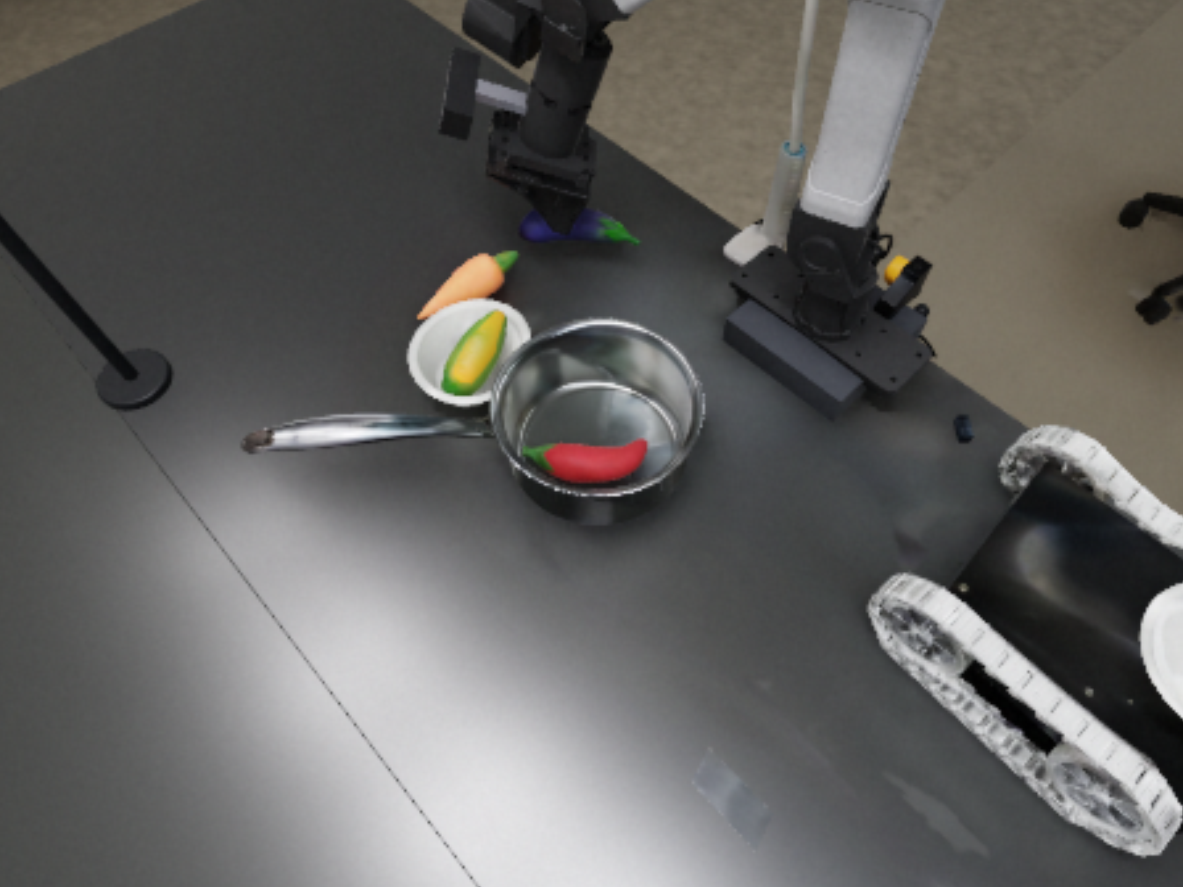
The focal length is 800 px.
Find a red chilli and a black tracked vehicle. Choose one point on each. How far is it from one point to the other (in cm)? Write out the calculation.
Red chilli: at (555, 455), depth ≈ 70.8 cm
Black tracked vehicle: at (1089, 590), depth ≈ 60.4 cm
Difference across the image ≈ 42.5 cm
Depth difference = 70.8 − 60.4 = 10.4 cm
Total distance = √(difference across the image² + depth difference²) = √(42.5² + 10.4²) = 43.8 cm
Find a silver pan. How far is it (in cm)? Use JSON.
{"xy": [635, 362], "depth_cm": 75.2}
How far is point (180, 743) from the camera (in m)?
0.62
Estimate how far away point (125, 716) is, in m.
0.63
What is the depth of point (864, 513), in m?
0.71
